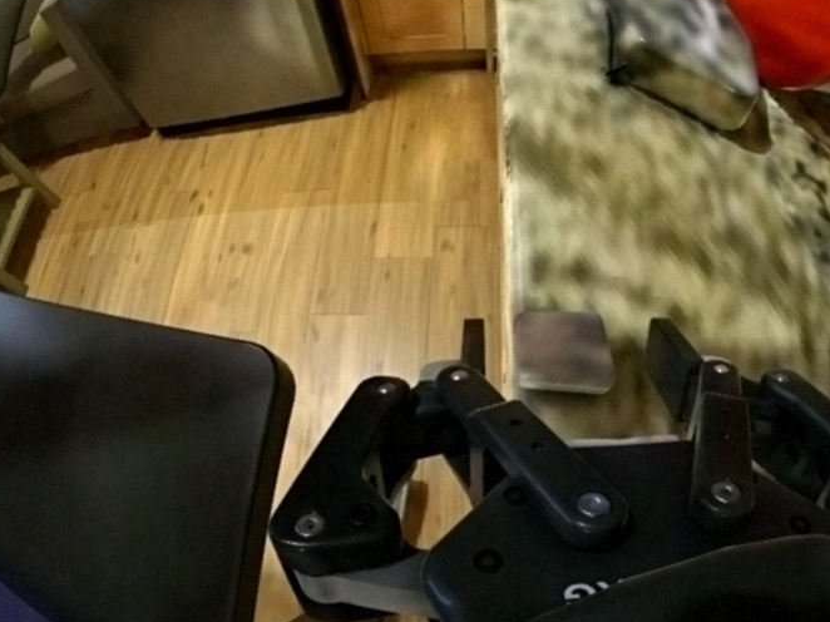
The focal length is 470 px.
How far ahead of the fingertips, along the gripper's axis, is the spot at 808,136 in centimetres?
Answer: The forward offset of the spot at 808,136 from the gripper's fingertips along the tool axis is 10.8 centimetres.
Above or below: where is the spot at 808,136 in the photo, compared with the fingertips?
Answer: The spot at 808,136 appears above the fingertips in the photo.
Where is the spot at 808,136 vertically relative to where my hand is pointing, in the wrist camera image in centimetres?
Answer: The vertical component of the spot at 808,136's offset from the gripper axis, in the wrist image, is 9.0 centimetres up.
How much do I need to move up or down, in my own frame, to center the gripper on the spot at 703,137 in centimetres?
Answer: In the gripper frame, the vertical correction needed to align with the spot at 703,137 is 7.7 centimetres up.
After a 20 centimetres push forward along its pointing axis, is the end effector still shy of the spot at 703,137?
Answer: no
